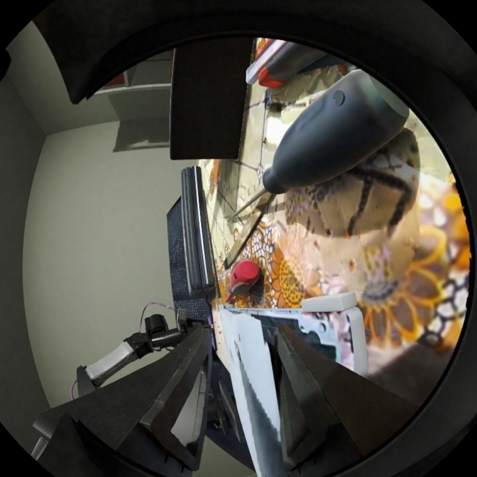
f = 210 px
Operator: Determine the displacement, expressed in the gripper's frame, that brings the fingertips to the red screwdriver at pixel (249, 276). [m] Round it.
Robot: Shift 0.01 metres to the right, 0.02 metres down and 0.10 metres forward.
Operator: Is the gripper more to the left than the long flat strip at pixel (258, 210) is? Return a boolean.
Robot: true
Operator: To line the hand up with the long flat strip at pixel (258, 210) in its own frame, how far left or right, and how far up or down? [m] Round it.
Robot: In the gripper frame, pointing the fingers straight at the long flat strip at pixel (258, 210) calls for a shift of 0.01 metres to the right and 0.04 metres up.
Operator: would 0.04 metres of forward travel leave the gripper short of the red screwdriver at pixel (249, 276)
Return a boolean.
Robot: true
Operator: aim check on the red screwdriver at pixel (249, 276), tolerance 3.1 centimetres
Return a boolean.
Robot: true
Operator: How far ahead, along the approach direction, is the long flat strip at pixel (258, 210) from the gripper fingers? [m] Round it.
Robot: Estimated 0.12 metres.
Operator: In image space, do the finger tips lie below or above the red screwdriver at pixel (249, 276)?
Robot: In the photo, the finger tips are below the red screwdriver at pixel (249, 276).
